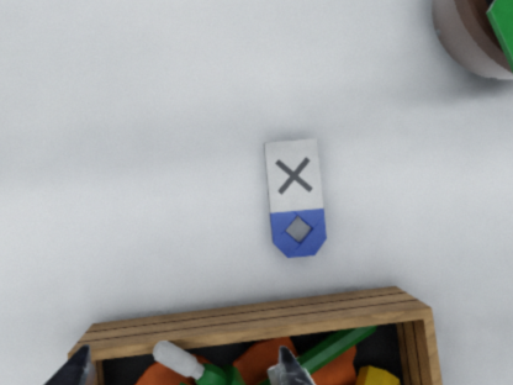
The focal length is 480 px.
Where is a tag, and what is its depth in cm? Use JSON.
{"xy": [284, 189], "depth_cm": 21.3}
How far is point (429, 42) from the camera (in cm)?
22.2
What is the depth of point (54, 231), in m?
0.21
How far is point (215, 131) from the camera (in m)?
0.22
